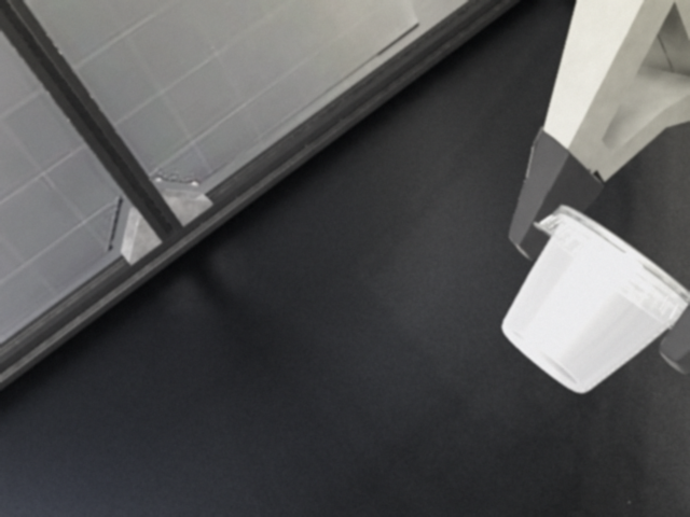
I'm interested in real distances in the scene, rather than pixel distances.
I'd like to know the distance between the point at 559,21 and the point at 644,463. Roughly is fine. Tell me briefly.
Answer:
About 39 centimeters, straight-line.
How far is the point at 636,441 from where the picture was taken? Roughly is fine. Tell me briefly.
Answer:
The camera is 34 centimeters from the point at 636,441.
distance the point at 662,239 and the point at 578,97
Roughly is fine. Tell me briefly.
Answer:
Roughly 25 centimeters.
how far is it the point at 347,212 to the point at 101,119
Roughly is fine. Tell me briefly.
Answer:
About 18 centimeters, straight-line.
How much deeper does the point at 347,212 sit in the image than the point at 644,463? Roughly is fine. Tell me briefly.
Answer:
My estimate is 19 centimeters.
Let me know the depth of the point at 662,239. Roughly is fine. Tell me briefly.
Answer:
It's about 41 centimeters away.
